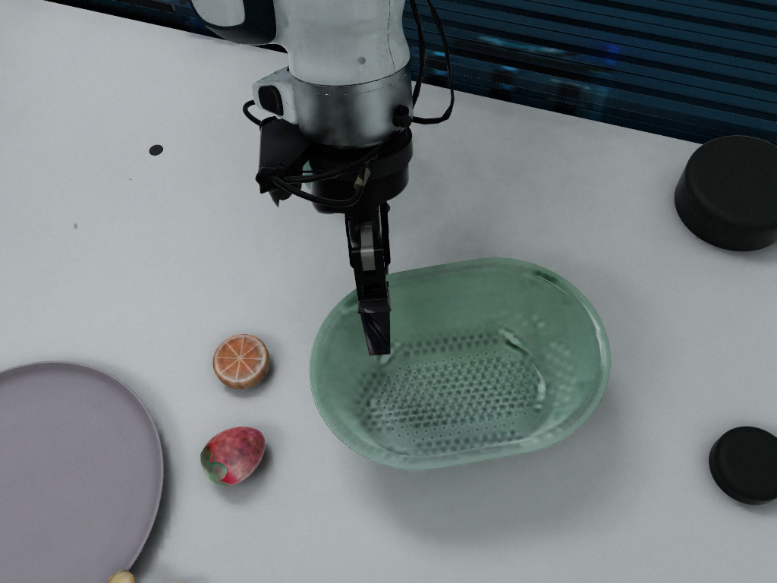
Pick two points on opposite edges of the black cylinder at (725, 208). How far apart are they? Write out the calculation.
True size ≈ 12.5 cm
Edge pixels: (725, 136), (725, 249)
Apparent size = 249 - 136 = 113 px
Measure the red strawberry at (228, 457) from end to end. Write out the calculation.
True size ≈ 6.1 cm
Edge pixels: (208, 478), (257, 429)
Apparent size = √((257 - 208)² + (478 - 429)²) = 69 px
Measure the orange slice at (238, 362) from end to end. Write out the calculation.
True size ≈ 5.5 cm
Edge pixels: (216, 374), (266, 349)
Apparent size = √((266 - 216)² + (374 - 349)²) = 56 px
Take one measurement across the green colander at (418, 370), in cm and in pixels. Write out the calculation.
True size ≈ 26.1 cm
Edge pixels: (311, 389), (607, 337)
Apparent size = √((607 - 311)² + (389 - 337)²) = 301 px
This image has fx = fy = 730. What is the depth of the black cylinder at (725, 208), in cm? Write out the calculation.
Depth = focal length · true size / apparent size = 730 · 12.5 / 113 = 80.8 cm
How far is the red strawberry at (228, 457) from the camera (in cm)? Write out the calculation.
Depth = focal length · true size / apparent size = 730 · 6.1 / 69 = 64.5 cm
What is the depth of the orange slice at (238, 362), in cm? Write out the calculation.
Depth = focal length · true size / apparent size = 730 · 5.5 / 56 = 71.7 cm
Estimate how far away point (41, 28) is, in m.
1.011
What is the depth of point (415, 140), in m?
0.879
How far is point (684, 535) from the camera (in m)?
0.642
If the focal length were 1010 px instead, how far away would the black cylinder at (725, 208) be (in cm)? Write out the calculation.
Depth = focal length · true size / apparent size = 1010 · 12.5 / 113 = 111.7 cm
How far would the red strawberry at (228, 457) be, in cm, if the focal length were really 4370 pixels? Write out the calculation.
Depth = focal length · true size / apparent size = 4370 · 6.1 / 69 = 386.3 cm
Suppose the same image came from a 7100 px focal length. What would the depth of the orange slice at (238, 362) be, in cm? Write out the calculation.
Depth = focal length · true size / apparent size = 7100 · 5.5 / 56 = 697.3 cm
